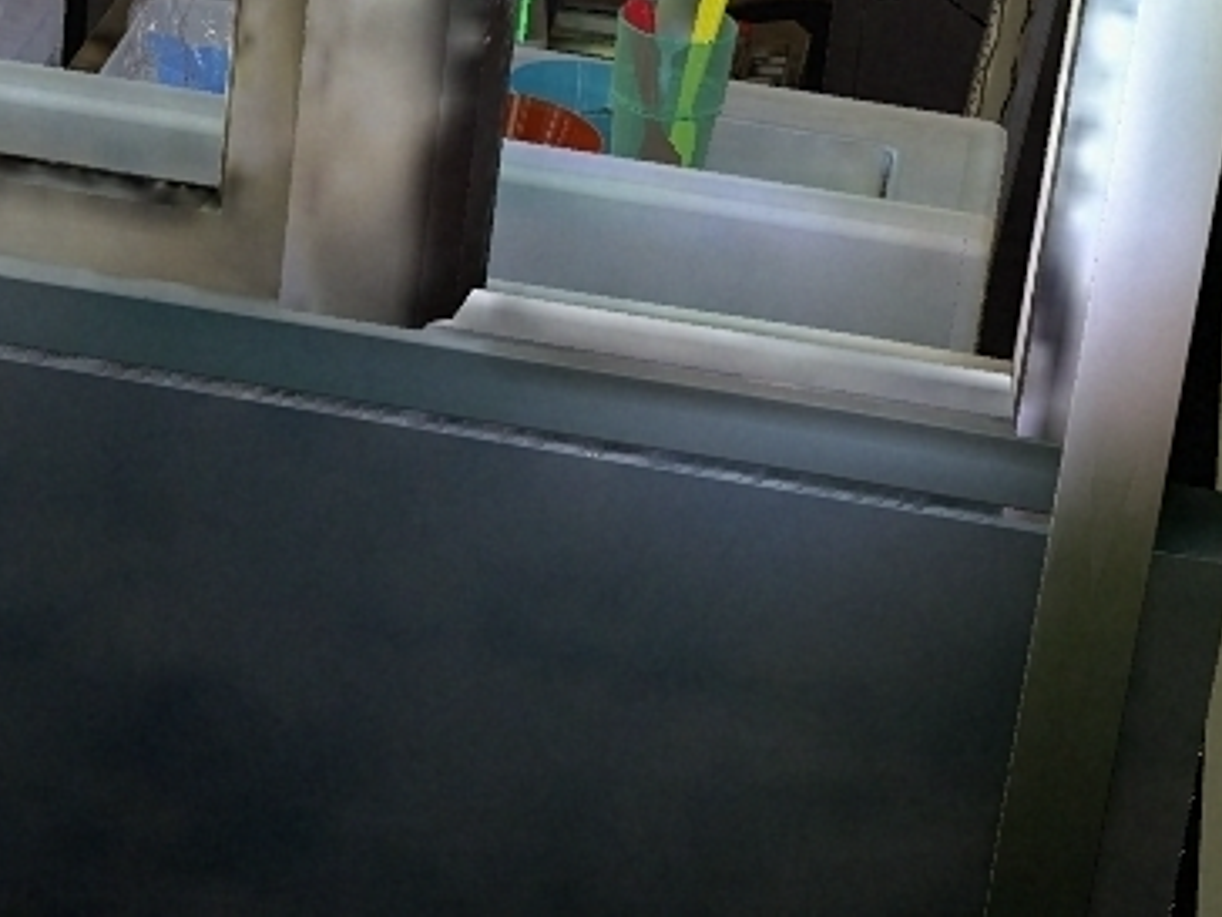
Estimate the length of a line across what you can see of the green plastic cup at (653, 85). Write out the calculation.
Actual size ~ 8.2 cm
Opposite edges: (611, 81), (725, 93)
Apparent size = sqrt((725 - 611)**2 + (93 - 81)**2) = 115 px
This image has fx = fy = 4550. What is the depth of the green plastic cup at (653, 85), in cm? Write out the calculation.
Distance = focal length * actual size / apparent size = 4550 * 8.2 / 115 = 324.4 cm
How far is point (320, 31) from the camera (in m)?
2.59
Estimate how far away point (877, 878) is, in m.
2.71
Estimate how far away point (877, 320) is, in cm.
287.7
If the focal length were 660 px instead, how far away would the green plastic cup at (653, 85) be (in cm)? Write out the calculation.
Distance = focal length * actual size / apparent size = 660 * 8.2 / 115 = 47.1 cm
